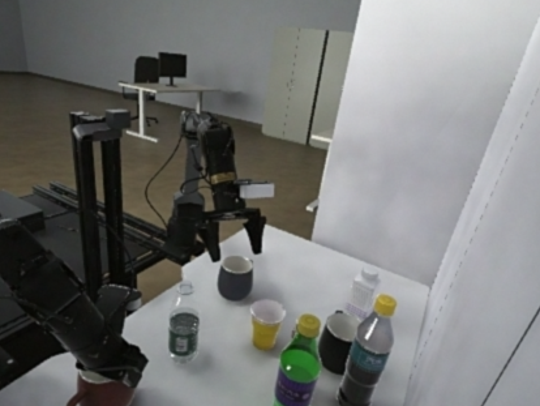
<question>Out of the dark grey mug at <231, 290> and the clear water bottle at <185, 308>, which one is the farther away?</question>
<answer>dark grey mug</answer>
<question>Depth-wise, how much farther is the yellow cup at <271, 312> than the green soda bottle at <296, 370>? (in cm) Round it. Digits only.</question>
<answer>27</answer>
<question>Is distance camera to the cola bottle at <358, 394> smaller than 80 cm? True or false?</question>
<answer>true</answer>
